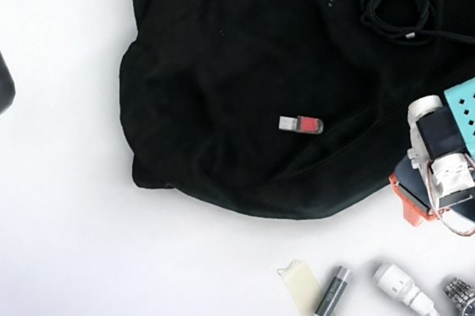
true width of the white dropper bottle at [398, 288] - 2.3 centimeters.
the silver wristwatch depth - 85.2 centimeters.
length (the white dropper bottle at [398, 288]) - 3.3 centimeters.
